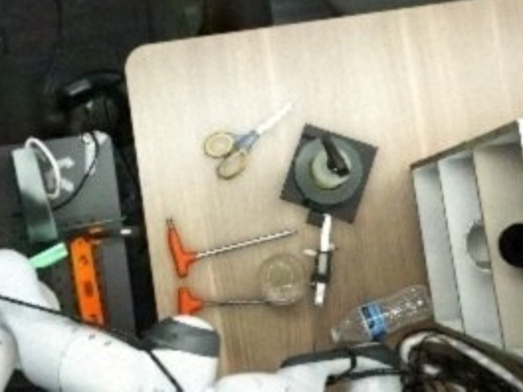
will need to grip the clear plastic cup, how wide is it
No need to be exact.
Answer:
0.1 meters
